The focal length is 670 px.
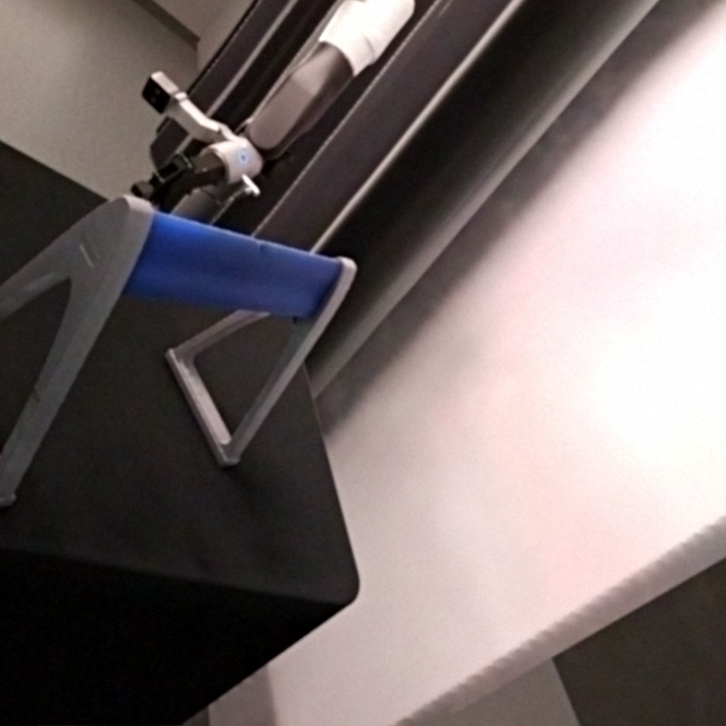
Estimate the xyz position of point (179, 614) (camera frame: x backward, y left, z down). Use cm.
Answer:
(-71.0, 19.0, 26.0)

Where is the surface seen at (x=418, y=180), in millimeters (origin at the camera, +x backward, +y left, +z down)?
(-1436, -122, -395)

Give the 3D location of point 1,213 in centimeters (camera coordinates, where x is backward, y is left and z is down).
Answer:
(-81.2, 43.0, -17.9)

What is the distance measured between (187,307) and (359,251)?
60.2 centimetres

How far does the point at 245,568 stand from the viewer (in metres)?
0.727

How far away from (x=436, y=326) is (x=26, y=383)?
2.849 feet

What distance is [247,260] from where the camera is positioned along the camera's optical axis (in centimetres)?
60.1

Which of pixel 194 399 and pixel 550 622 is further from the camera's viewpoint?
pixel 550 622

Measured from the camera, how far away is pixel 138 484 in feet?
2.284

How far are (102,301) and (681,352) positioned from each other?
2.742 ft

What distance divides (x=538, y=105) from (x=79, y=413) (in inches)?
38.99

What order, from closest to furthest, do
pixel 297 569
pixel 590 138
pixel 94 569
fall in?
pixel 94 569 → pixel 297 569 → pixel 590 138

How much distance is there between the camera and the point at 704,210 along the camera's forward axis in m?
1.052

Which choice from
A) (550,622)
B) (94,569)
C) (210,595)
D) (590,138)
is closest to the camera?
(94,569)

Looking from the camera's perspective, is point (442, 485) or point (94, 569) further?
point (442, 485)

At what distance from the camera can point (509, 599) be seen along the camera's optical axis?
105.0cm

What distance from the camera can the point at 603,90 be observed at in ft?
4.273

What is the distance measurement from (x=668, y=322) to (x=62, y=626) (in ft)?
2.972

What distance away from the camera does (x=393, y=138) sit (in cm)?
162.5

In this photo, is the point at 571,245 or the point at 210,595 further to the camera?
the point at 571,245

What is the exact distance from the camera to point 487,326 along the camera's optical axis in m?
1.290

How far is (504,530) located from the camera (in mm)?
1100

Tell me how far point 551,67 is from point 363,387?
75.6 cm
